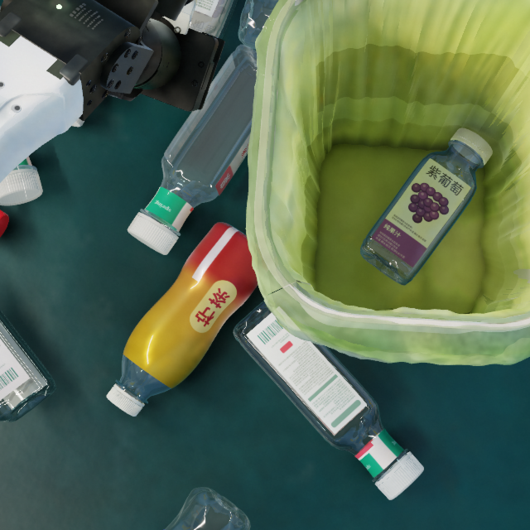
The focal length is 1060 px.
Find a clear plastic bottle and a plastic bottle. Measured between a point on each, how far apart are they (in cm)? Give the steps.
Clear plastic bottle: at (301, 378), depth ≈ 91.1 cm
Plastic bottle: at (433, 214), depth ≈ 93.3 cm
Gap in the image plane ≈ 18.3 cm
Depth gap = 93.3 - 91.1 = 2.2 cm
Total distance = √(gap in the image plane² + depth gap²) = √(18.3² + 2.2²) = 18.4 cm
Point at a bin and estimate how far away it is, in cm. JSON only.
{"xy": [378, 317], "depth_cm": 68.2}
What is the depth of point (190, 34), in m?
0.86
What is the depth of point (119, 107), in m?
1.00
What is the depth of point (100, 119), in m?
0.99
